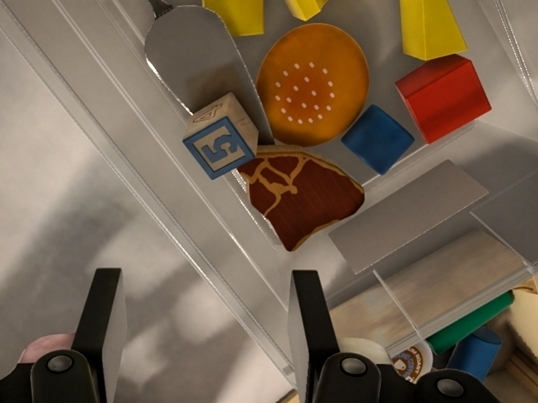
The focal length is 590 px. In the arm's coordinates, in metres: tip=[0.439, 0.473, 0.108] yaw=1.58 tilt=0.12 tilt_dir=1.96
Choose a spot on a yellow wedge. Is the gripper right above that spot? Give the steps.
Yellow wedge: pixel (439, 34)
Going straight down, the gripper lands at: (174, 141)
Error right in the picture ≈ 0.143 m
Error up in the picture ≈ 0.049 m
Picture right, in the arm's axes = (cos(yaw), sin(yaw)) = (cos(1.58), sin(1.58)) = (-0.009, 1.000)
Picture up, in the arm's axes = (-sin(yaw), cos(yaw)) = (-1.000, -0.009)
Move = error right × picture right + error up × picture up = 0.143 × (-0.009, 1.000) + 0.049 × (-1.000, -0.009) = (-0.050, 0.143) m
New position = tip + move = (0.439, 0.473) + (-0.050, 0.143) = (0.389, 0.616) m
Length of the move = √((-0.050)² + 0.143²) = 0.151 m
Lined up (within 0.02 m)? 0.151 ≥ 0.02, so no
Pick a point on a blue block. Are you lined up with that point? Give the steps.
Blue block: pixel (368, 141)
Going straight down, the gripper lands at: (174, 141)
Error right in the picture ≈ 0.113 m
Error up in the picture ≈ -0.010 m
Picture right, in the arm's axes = (cos(yaw), sin(yaw)) = (cos(1.58), sin(1.58)) = (-0.009, 1.000)
Picture up, in the arm's axes = (-sin(yaw), cos(yaw)) = (-1.000, -0.009)
Move = error right × picture right + error up × picture up = 0.113 × (-0.009, 1.000) + (-0.010) × (-1.000, -0.009) = (0.009, 0.113) m
New position = tip + move = (0.439, 0.473) + (0.009, 0.113) = (0.448, 0.586) m
Length of the move = √(0.009² + 0.113²) = 0.113 m
Lined up (within 0.02 m)? 0.113 ≥ 0.02, so no
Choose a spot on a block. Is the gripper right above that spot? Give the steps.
Block: pixel (207, 138)
Going straight down, the gripper lands at: (174, 141)
Error right in the picture ≈ 0.018 m
Error up in the picture ≈ -0.002 m
Picture right, in the arm's axes = (cos(yaw), sin(yaw)) = (cos(1.58), sin(1.58)) = (-0.009, 1.000)
Picture up, in the arm's axes = (-sin(yaw), cos(yaw)) = (-1.000, -0.009)
Move = error right × picture right + error up × picture up = 0.018 × (-0.009, 1.000) + (-0.002) × (-1.000, -0.009) = (0.002, 0.018) m
New position = tip + move = (0.439, 0.473) + (0.002, 0.018) = (0.441, 0.491) m
Length of the move = √(0.002² + 0.018²) = 0.018 m
Lined up (within 0.02 m)? 0.018 < 0.02, so yes
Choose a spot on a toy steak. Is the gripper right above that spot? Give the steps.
Toy steak: pixel (295, 180)
Going straight down, the gripper lands at: (174, 141)
Error right in the picture ≈ 0.073 m
Error up in the picture ≈ -0.034 m
Picture right, in the arm's axes = (cos(yaw), sin(yaw)) = (cos(1.58), sin(1.58)) = (-0.009, 1.000)
Picture up, in the arm's axes = (-sin(yaw), cos(yaw)) = (-1.000, -0.009)
Move = error right × picture right + error up × picture up = 0.073 × (-0.009, 1.000) + (-0.034) × (-1.000, -0.009) = (0.033, 0.073) m
New position = tip + move = (0.439, 0.473) + (0.033, 0.073) = (0.472, 0.546) m
Length of the move = √(0.033² + 0.073²) = 0.080 m
Lined up (within 0.02 m)? 0.080 ≥ 0.02, so no
